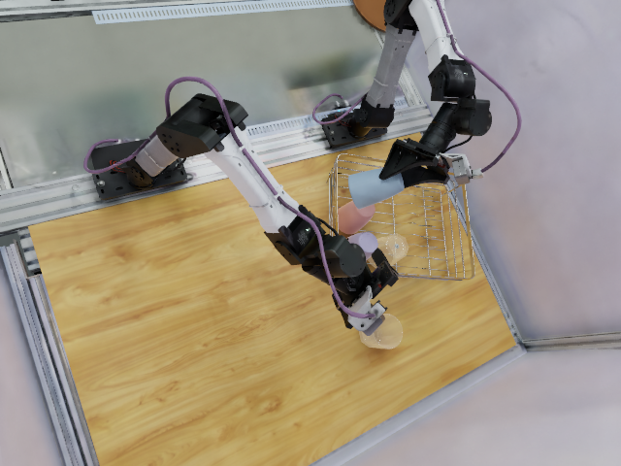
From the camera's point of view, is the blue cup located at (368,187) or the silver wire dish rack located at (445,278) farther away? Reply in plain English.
The silver wire dish rack, I'd say.
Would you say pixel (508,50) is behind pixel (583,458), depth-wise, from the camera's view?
Yes
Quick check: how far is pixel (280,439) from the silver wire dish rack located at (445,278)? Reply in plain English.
roughly 56.8 centimetres
